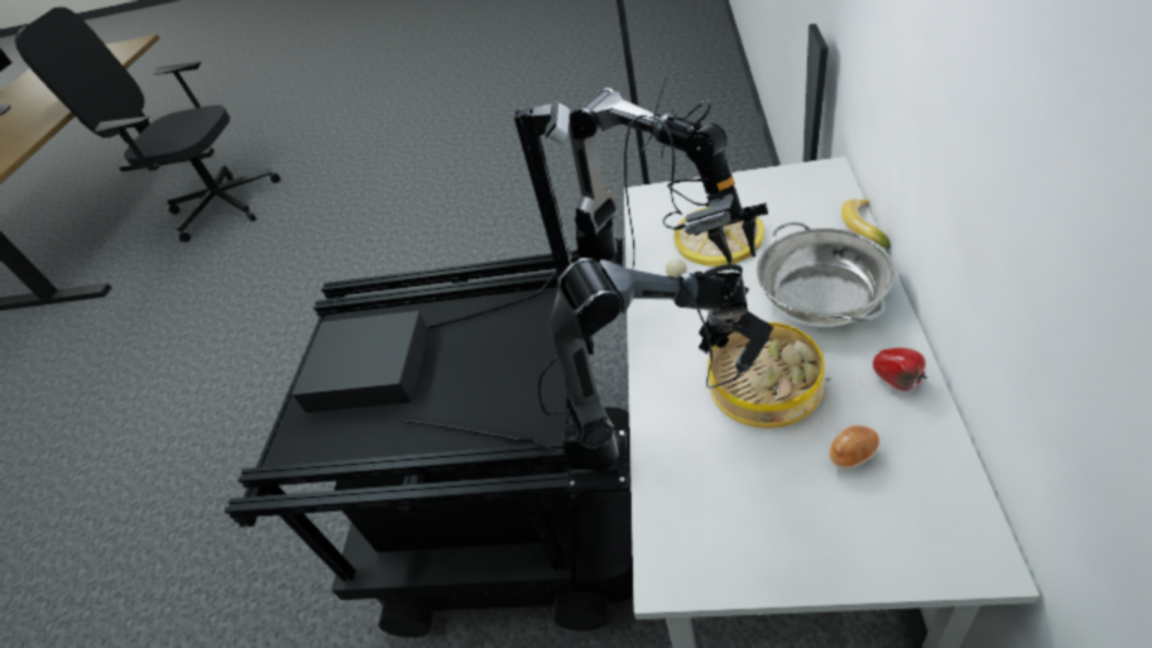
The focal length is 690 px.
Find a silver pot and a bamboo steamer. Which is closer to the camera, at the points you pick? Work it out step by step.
Silver pot: at (854, 275), depth ≈ 154.2 cm
Bamboo steamer: at (756, 413), depth ≈ 128.5 cm
Comparison: 128.5 < 154.2
Closer to the camera: bamboo steamer
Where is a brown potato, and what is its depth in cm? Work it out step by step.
Pixel: (854, 450)
Edges: (835, 465), (871, 429)
Size in the image = sqrt((871 - 835)^2 + (465 - 429)^2) = 51 px
Actual size ≈ 8.9 cm
Depth = focal length * actual size / size in the image = 690 * 8.9 / 51 = 120.4 cm
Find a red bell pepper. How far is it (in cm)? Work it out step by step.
Pixel: (897, 371)
Edges: (899, 348), (899, 391)
Size in the image = 391 - 348 = 43 px
Actual size ≈ 8.1 cm
Depth = focal length * actual size / size in the image = 690 * 8.1 / 43 = 130.0 cm
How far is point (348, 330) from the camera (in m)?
1.667
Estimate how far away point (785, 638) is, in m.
1.747
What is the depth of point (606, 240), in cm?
165.7
